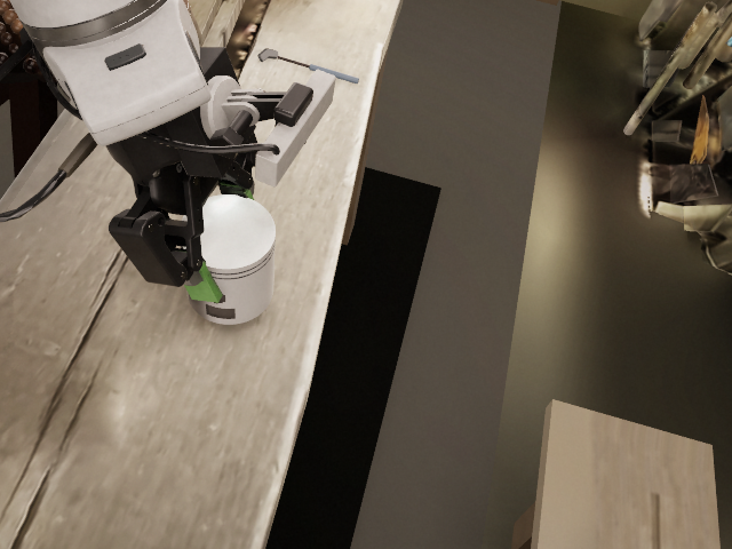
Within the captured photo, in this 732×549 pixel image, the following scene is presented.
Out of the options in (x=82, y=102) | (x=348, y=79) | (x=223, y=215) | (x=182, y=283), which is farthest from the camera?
(x=348, y=79)

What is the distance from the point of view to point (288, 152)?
406 millimetres

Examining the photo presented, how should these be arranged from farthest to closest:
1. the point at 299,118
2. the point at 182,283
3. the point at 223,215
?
the point at 223,215
the point at 182,283
the point at 299,118

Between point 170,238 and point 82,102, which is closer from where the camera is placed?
point 82,102

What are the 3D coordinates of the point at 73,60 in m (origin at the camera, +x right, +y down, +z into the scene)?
(-0.151, -0.110, 0.377)

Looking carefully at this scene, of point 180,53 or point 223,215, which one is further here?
point 223,215

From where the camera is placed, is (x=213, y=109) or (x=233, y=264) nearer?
(x=213, y=109)

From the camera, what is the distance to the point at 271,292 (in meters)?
0.582

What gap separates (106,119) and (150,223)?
0.097 m

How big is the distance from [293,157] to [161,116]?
8.0 centimetres

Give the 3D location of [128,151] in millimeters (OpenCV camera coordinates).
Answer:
(-142, -73, 439)

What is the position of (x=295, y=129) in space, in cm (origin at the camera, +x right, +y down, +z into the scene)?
(-3.9, -8.0, 40.9)

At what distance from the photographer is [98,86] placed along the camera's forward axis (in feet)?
1.205

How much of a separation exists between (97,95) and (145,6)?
0.184ft

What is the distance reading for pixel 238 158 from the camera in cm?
55.2

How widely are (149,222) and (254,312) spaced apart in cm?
14.7

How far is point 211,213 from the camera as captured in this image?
0.533 meters

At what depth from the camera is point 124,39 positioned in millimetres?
380

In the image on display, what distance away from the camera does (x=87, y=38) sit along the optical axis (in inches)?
14.83

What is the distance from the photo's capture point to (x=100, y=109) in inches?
14.22

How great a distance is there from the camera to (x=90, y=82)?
369 millimetres

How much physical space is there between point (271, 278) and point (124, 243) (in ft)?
0.444

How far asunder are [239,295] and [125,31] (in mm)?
218
